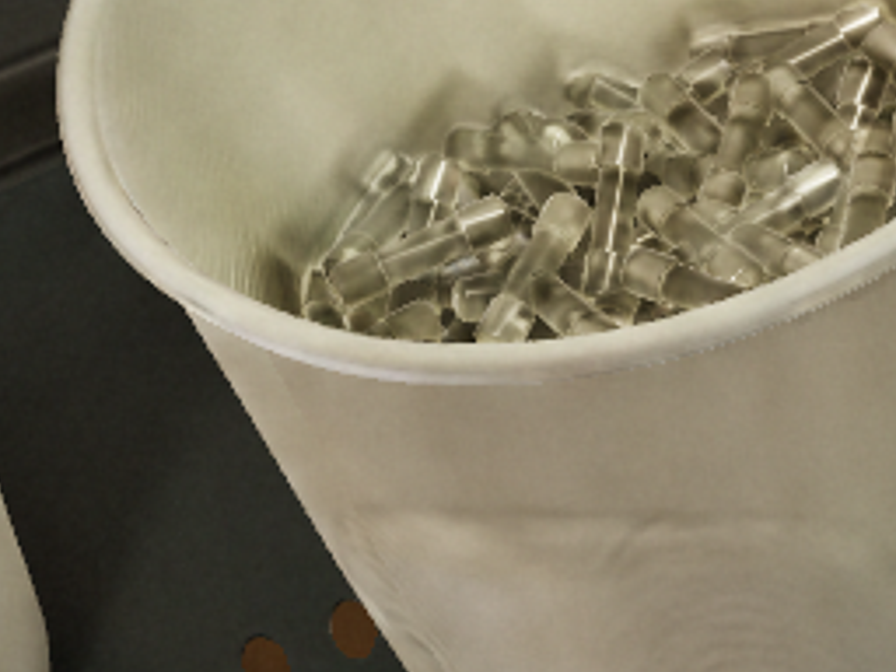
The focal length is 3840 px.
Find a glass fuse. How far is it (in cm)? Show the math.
Pixel: (355, 281)
Edges: (336, 290), (506, 213)
Apparent size = sqrt((506 - 336)**2 + (290 - 213)**2) = 187 px
Actual size ~ 2.0 cm
Distance from the camera = focal length * actual size / apparent size = 3840 * 2.0 / 187 = 41.1 cm
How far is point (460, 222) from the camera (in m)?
0.412
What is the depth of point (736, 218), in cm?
41.1
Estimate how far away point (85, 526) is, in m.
0.449
